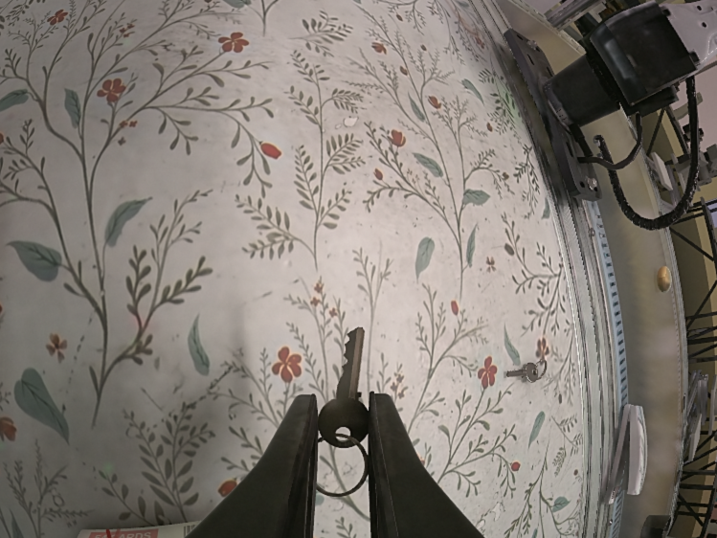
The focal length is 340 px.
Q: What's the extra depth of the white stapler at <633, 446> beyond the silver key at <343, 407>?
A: Approximately 14.1 cm.
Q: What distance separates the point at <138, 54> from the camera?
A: I'd estimate 13.2 cm.
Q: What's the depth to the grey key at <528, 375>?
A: The grey key at <528, 375> sits about 20.2 cm away.
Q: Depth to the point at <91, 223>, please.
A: That's 11.3 cm.
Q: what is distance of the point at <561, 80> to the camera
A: Looks like 24.3 cm.
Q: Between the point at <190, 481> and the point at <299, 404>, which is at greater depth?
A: I think the point at <190, 481>.
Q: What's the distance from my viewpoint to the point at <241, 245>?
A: About 14.2 cm from the camera.
